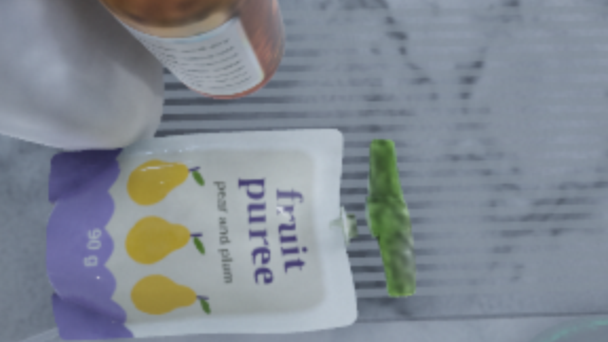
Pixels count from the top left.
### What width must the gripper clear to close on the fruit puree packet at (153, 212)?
about 3.0 inches

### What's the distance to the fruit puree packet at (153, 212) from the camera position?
about 8.2 inches

